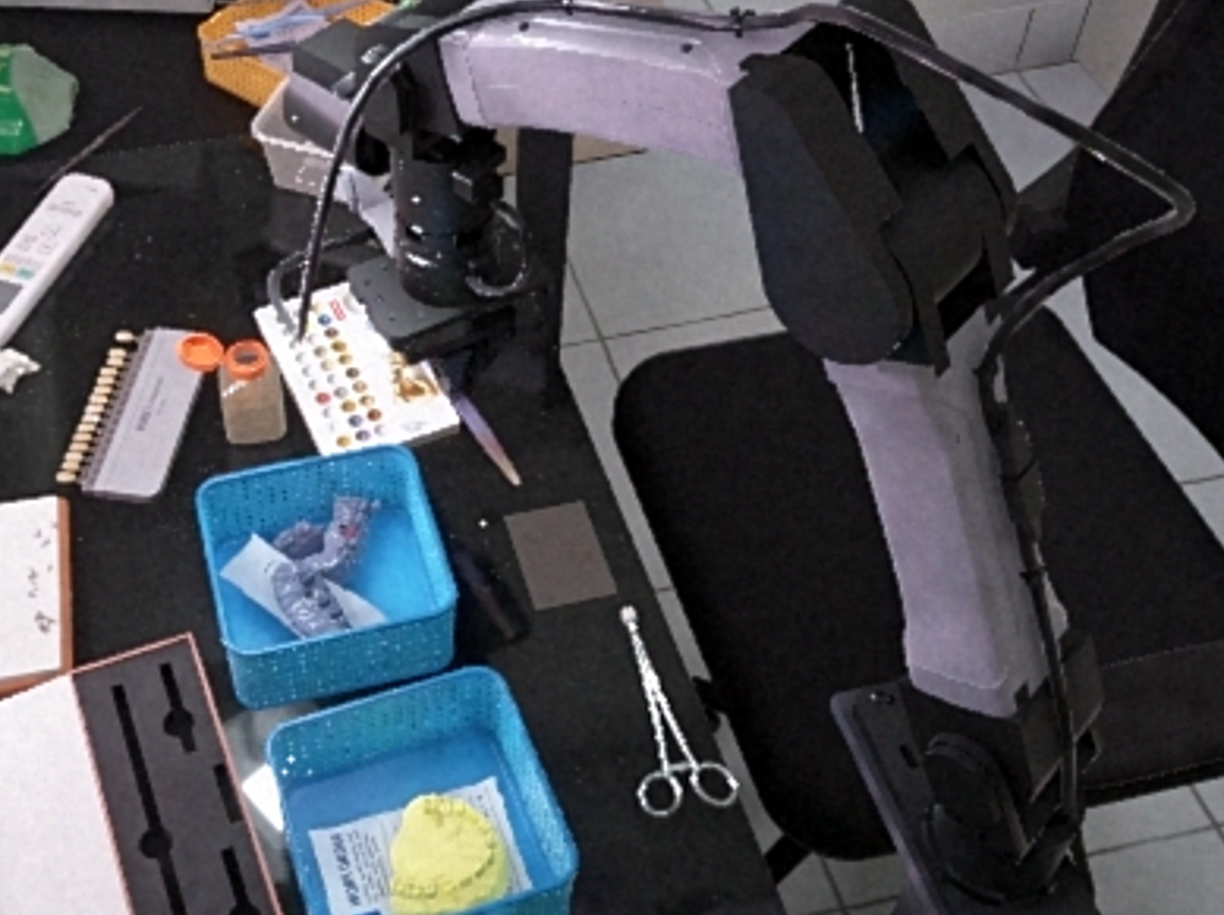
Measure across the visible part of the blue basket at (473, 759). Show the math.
Physical size ≈ 13.7 cm
Edge pixels: (296, 868), (550, 792)
Apparent size = √((550 − 296)² + (868 − 792)²) = 265 px
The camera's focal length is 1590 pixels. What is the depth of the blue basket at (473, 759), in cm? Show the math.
Distance = focal length × physical size / apparent size = 1590 × 13.7 / 265 = 82.2 cm
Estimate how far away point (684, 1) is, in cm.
269.6
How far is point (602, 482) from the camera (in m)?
1.026
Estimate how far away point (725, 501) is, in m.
1.319
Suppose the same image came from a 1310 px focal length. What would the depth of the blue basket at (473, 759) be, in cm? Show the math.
Distance = focal length × physical size / apparent size = 1310 × 13.7 / 265 = 67.7 cm
